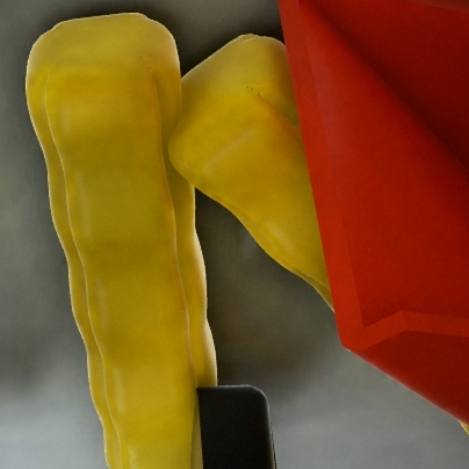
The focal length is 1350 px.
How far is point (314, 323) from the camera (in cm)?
14.1
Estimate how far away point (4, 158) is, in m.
0.127
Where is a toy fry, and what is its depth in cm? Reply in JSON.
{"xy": [137, 229], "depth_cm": 11.7}
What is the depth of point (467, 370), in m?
0.091
